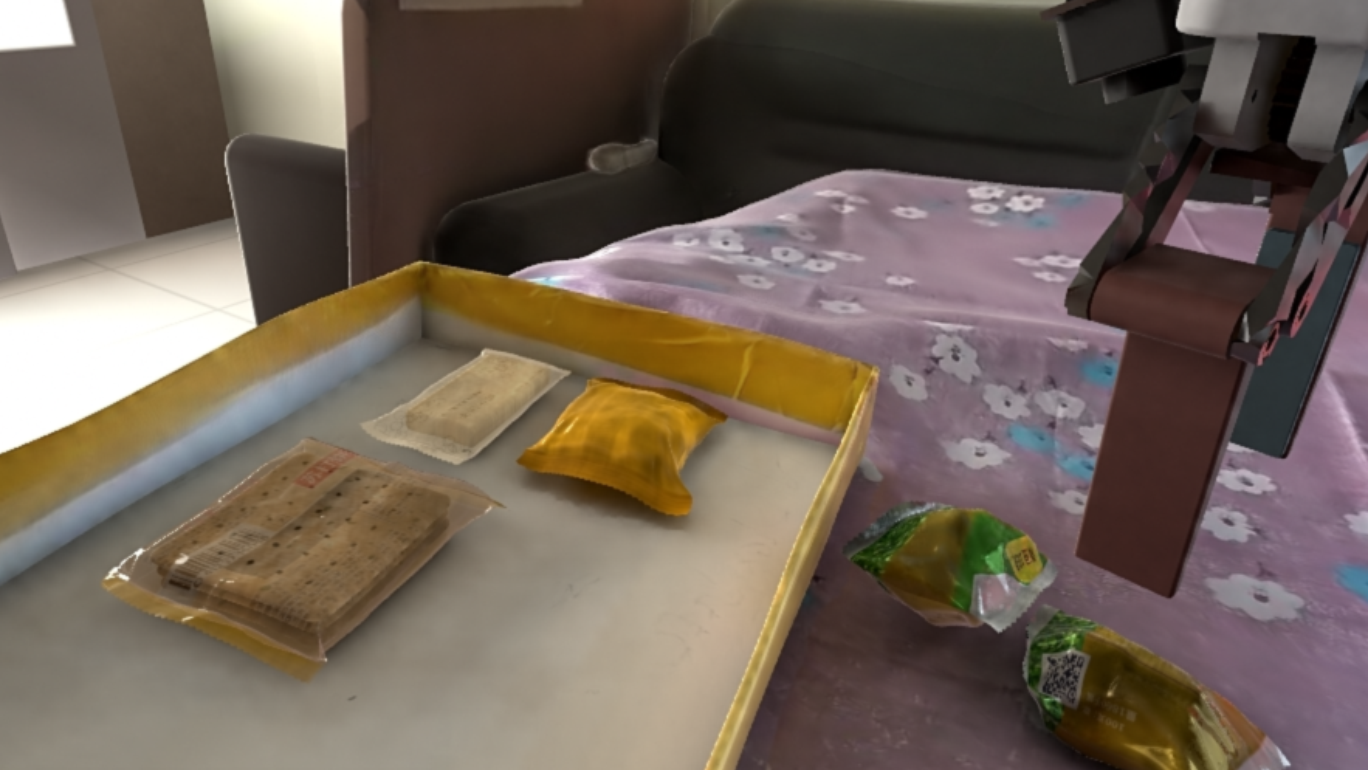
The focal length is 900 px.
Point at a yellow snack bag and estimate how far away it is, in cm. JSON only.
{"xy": [651, 457], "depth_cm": 33.1}
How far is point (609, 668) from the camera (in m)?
0.260
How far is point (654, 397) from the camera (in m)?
0.363
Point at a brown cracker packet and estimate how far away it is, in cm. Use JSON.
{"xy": [326, 574], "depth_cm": 26.1}
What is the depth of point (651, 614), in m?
0.282
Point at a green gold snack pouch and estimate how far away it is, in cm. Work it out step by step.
Pixel: (1099, 702)
Edge pixels: (1120, 768), (1174, 664)
Size in the image = sqrt((1174 - 1120)^2 + (768 - 664)^2) = 117 px
Actual size: about 3.1 cm
Distance from the camera = focal length * actual size / size in the image = 900 * 3.1 / 117 = 23.8 cm
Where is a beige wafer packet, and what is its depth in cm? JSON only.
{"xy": [460, 414], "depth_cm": 35.8}
